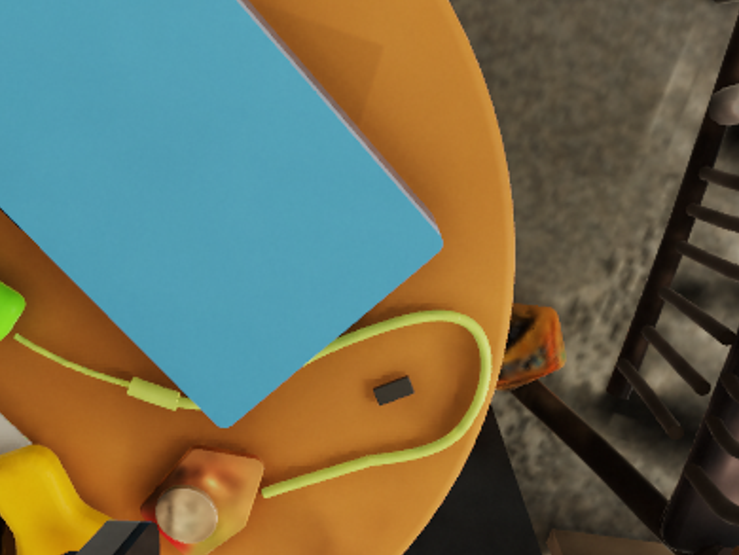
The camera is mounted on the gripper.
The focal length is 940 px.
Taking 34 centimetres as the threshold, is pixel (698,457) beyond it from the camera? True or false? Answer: True
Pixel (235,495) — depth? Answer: 29.8 centimetres
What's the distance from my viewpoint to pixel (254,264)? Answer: 24.9 centimetres
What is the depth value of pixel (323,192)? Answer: 24.4 centimetres
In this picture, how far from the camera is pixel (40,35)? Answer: 23.5 centimetres
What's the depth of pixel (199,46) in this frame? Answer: 23.6 centimetres
